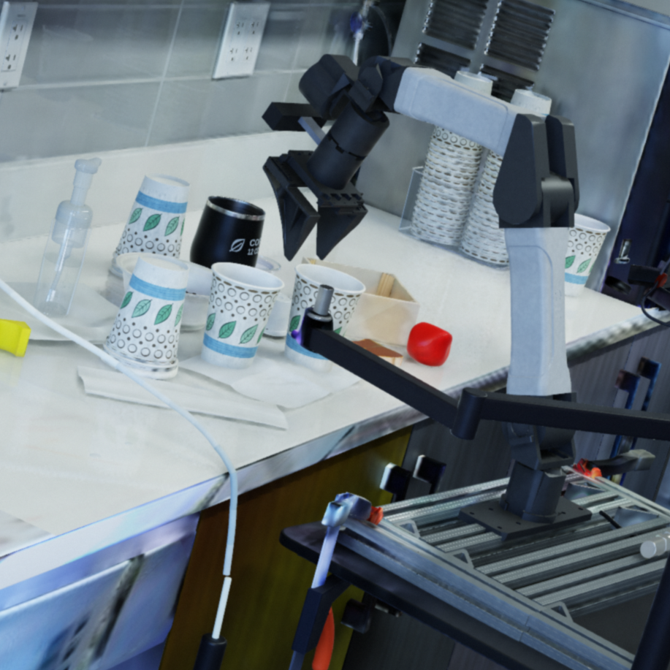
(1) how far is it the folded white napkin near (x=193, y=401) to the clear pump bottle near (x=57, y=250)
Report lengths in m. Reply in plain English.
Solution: 0.30 meters or so.
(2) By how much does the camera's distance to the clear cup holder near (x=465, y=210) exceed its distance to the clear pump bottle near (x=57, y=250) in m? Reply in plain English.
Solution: Close to 0.90 meters.
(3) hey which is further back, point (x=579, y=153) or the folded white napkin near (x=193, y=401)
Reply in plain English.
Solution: point (x=579, y=153)
